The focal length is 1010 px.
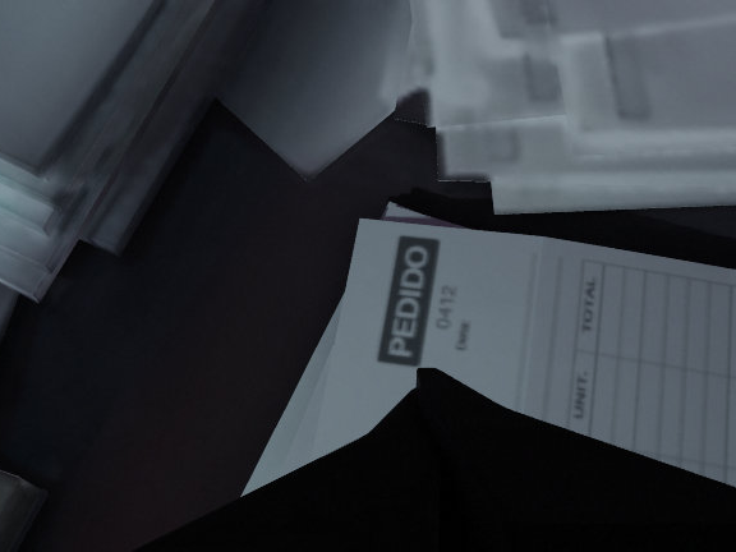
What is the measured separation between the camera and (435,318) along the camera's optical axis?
0.258 m

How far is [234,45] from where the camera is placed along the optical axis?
0.967ft

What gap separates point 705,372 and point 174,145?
0.155 meters

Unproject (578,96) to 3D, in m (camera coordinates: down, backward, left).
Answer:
(-0.050, -0.282, -0.059)

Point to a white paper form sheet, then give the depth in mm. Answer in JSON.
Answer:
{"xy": [304, 447], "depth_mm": 249}

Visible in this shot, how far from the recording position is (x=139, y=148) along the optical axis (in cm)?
28.3

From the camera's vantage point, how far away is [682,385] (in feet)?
0.822

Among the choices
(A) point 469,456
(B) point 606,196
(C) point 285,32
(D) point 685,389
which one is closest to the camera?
(A) point 469,456

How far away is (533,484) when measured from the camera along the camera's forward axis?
0.218ft

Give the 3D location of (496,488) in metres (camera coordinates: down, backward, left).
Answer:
(0.014, -0.065, -0.008)

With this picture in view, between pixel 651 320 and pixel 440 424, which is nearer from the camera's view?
pixel 440 424

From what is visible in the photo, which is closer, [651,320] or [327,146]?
[651,320]

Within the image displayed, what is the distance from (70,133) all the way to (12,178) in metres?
0.018

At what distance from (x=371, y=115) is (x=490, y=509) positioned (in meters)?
0.235

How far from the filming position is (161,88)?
28.1 cm

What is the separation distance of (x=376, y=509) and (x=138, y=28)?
216mm

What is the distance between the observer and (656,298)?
0.259 m

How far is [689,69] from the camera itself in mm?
286
